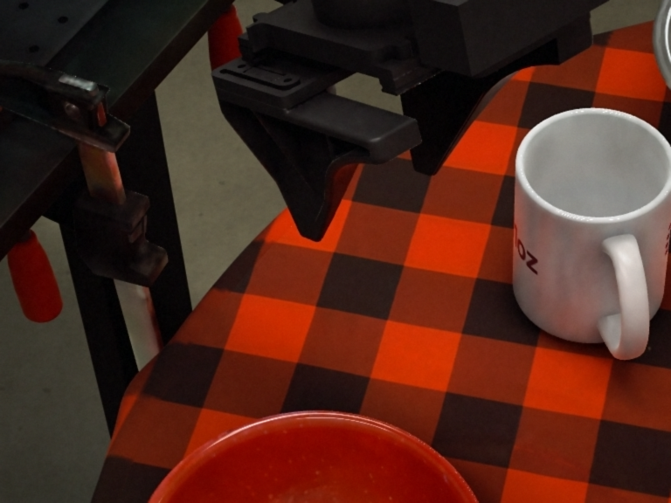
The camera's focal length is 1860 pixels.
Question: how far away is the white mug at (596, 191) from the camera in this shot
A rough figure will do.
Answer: 40 inches

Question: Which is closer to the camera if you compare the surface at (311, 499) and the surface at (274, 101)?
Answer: The surface at (274, 101)

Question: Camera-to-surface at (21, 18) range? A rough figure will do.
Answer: 38 inches

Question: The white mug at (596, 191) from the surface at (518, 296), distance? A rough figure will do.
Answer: 3 inches

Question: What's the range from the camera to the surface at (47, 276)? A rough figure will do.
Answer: 40 inches

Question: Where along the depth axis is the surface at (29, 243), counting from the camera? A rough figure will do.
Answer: 40 inches

